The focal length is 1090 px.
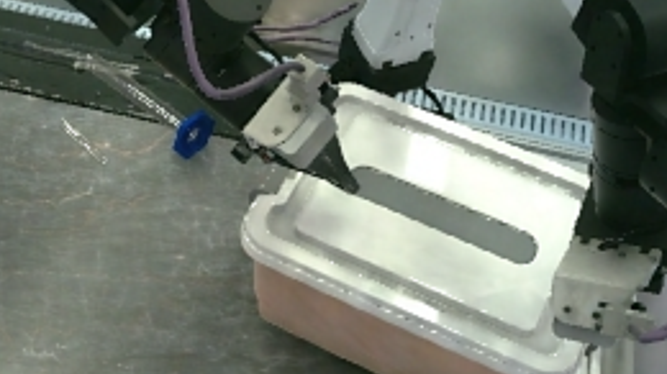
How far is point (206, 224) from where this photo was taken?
1.097 meters

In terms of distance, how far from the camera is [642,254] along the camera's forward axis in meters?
0.785

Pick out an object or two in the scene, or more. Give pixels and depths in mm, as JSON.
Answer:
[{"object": "clear measuring cylinder", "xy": [193, 142], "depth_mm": 1138}]

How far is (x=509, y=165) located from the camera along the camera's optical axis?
3.297 ft

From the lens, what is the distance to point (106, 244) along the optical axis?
106.5 centimetres

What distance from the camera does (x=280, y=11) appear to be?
129.0cm

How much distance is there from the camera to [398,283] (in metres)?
0.911

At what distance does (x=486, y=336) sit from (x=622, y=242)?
0.150 meters

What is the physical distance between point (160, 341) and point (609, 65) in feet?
1.646

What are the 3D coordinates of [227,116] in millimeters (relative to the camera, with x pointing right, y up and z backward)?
(-81, 54, -825)

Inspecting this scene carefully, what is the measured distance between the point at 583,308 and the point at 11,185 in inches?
23.68

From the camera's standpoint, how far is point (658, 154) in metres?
0.707

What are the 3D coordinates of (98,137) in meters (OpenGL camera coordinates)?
(-0.251, 0.054, -1.145)

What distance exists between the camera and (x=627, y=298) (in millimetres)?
749
